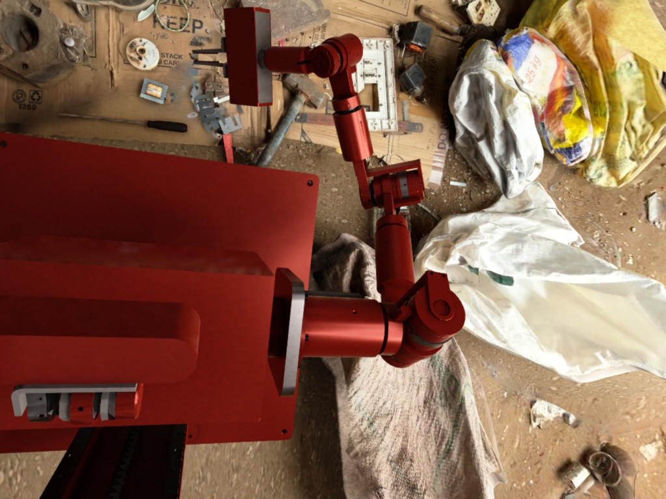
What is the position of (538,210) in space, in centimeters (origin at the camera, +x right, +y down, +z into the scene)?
(57.3, -10.8, 117.8)

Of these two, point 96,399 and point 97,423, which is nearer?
point 96,399

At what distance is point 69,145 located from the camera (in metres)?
0.73

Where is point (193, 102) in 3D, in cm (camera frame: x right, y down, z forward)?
(-33.3, -35.1, 101.0)

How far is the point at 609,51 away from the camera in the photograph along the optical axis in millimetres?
1125

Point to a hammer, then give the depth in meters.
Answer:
[309,91], 1.052 meters

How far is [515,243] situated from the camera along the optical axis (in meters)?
1.01

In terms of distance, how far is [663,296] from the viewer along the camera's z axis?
3.802 feet

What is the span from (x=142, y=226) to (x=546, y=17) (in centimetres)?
111.9

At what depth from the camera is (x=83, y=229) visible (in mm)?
749

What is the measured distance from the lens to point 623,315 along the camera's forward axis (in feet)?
3.67

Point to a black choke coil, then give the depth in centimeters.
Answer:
[419, 41], 109.8 centimeters

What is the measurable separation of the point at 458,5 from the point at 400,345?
99.0cm

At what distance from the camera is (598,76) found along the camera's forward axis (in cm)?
117.4

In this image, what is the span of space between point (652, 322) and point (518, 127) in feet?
2.14

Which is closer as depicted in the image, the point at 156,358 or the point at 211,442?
the point at 156,358

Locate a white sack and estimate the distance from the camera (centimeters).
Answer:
[491,107], 103.7 centimeters

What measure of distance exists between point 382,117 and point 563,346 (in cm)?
75.0

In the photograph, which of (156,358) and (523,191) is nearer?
(156,358)

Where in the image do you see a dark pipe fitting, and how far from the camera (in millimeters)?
(624, 471), 1528 millimeters

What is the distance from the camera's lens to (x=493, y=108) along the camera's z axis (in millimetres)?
1039
